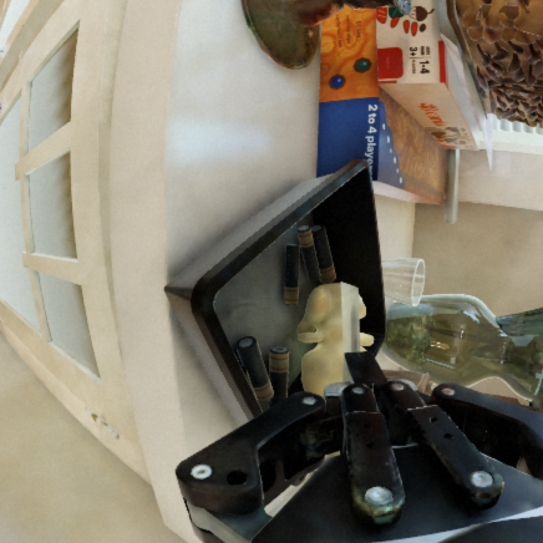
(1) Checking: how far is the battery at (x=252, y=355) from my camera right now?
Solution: 21.3 centimetres.
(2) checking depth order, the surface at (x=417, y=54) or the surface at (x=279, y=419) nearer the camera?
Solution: The surface at (x=279, y=419).
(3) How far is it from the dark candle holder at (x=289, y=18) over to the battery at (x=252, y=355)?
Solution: 22.6 centimetres.
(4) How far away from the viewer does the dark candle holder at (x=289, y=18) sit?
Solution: 19.9 centimetres.
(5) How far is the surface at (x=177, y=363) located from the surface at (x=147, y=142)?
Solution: 12.2 centimetres.
